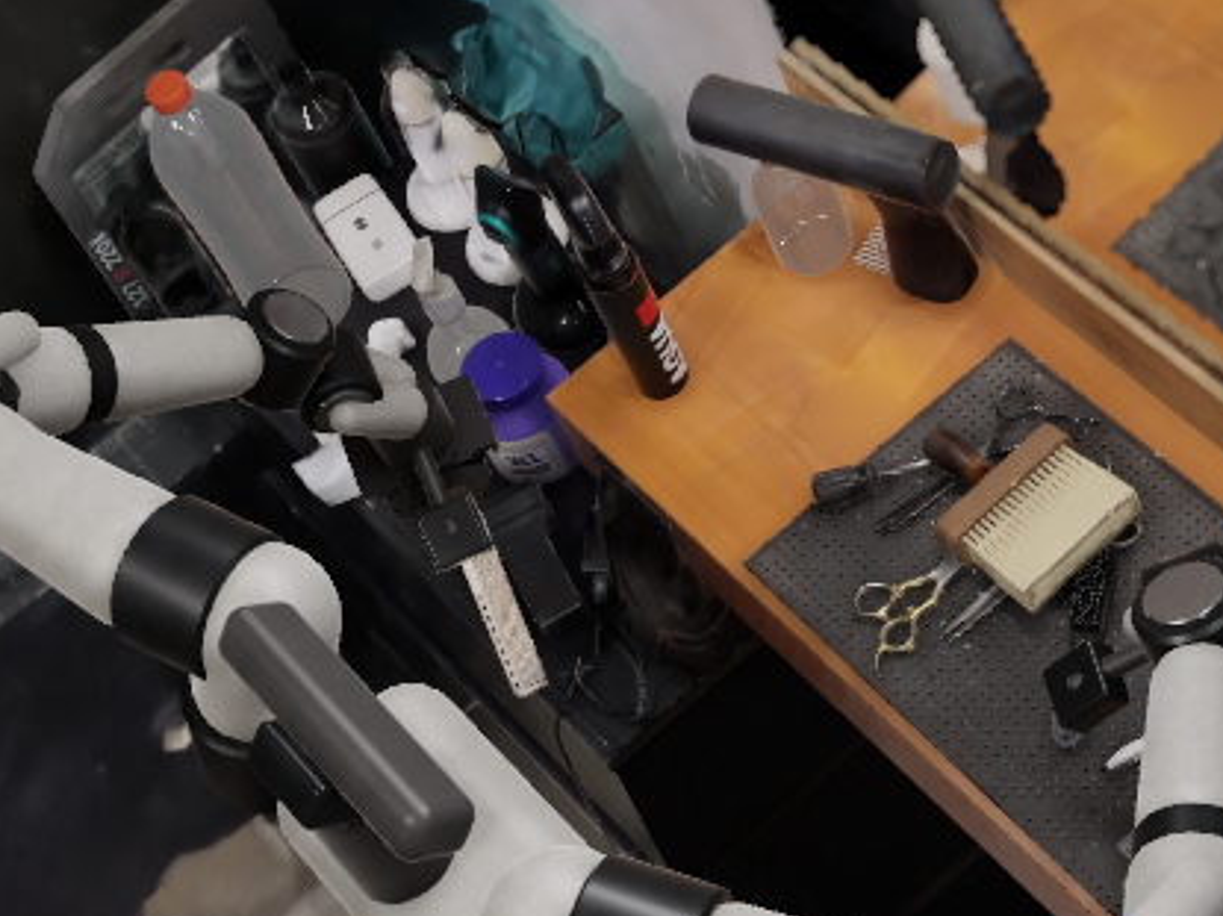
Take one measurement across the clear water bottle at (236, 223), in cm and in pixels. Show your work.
Physical span ≈ 8.2 cm
Edges: (206, 243), (291, 189)
Apparent span = √((291 − 206)² + (243 − 189)²) = 101 px
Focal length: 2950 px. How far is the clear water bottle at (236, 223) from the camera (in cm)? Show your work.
Distance = focal length × physical span / apparent span = 2950 × 8.2 / 101 = 239.5 cm
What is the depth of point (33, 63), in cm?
247.4
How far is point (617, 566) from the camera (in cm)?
218.4
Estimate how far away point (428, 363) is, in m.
2.471
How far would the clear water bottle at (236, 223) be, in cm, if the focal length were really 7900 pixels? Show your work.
Distance = focal length × physical span / apparent span = 7900 × 8.2 / 101 = 641.4 cm
